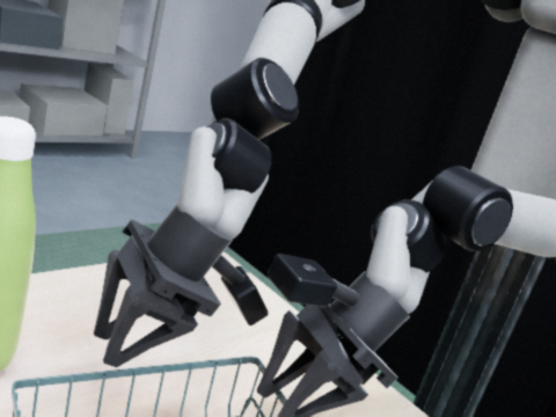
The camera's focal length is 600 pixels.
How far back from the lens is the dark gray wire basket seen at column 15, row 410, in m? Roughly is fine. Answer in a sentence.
The dark gray wire basket seen at column 15, row 410 sits about 0.5 m away.
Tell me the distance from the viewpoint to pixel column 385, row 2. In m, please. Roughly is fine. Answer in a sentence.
It's about 2.0 m away.
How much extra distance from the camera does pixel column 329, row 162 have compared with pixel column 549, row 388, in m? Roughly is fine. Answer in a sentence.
Pixel column 329, row 162 is 0.5 m farther back.
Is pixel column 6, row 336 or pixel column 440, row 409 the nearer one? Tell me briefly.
Going with pixel column 6, row 336.
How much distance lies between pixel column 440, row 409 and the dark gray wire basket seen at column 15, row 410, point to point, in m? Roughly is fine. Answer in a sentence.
It's about 0.8 m.
